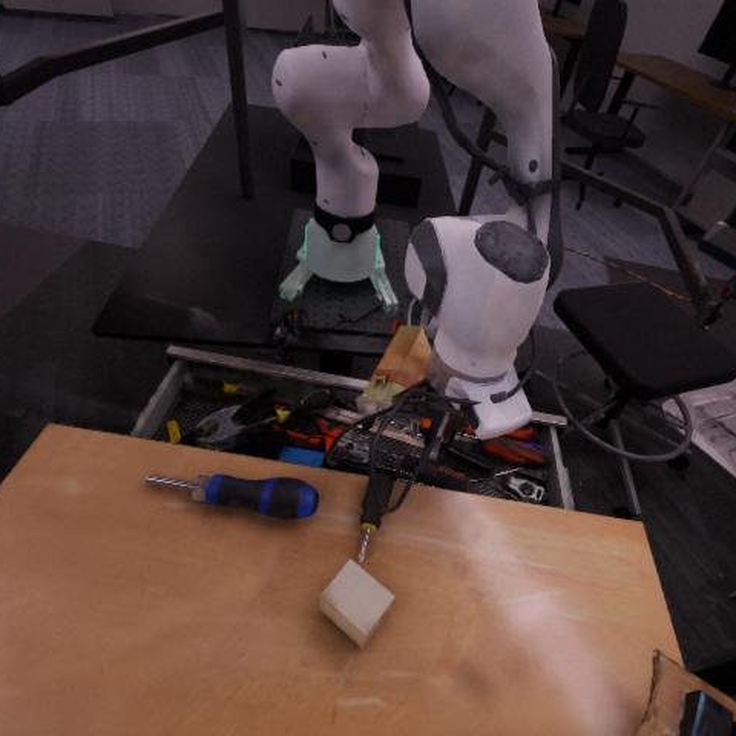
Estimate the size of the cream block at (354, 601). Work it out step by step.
Physical size ≈ 5.5 cm
Edge pixels: (331, 582), (380, 623)
Apparent size = √((380 - 331)² + (623 - 582)²) = 64 px
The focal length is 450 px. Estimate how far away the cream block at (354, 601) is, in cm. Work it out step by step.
Depth = focal length × physical size / apparent size = 450 × 5.5 / 64 = 38.7 cm
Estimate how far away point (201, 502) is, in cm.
48.1
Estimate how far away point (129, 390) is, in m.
1.605
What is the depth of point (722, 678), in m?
0.794
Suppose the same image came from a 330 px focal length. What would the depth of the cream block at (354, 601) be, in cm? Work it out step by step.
Depth = focal length × physical size / apparent size = 330 × 5.5 / 64 = 28.4 cm
